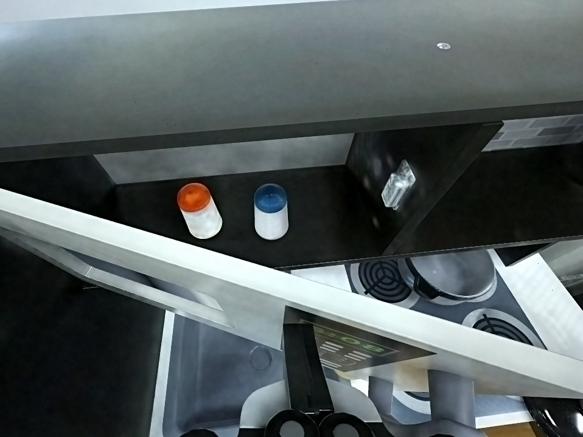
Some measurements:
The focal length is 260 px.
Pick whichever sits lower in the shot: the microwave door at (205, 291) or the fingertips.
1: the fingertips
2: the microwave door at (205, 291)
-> 1
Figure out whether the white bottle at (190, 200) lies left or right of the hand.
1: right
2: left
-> 2
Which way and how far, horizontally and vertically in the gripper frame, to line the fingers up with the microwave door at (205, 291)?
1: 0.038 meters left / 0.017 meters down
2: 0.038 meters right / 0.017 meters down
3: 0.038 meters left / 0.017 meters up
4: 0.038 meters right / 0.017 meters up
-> 3
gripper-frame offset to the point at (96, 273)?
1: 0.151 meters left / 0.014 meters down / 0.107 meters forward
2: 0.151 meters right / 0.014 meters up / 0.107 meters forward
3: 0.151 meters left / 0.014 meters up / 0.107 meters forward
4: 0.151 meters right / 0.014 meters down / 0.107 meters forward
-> 1
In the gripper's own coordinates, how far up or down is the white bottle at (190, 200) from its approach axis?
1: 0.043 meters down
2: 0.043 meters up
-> 2
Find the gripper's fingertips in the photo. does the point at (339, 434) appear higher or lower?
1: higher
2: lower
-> 2
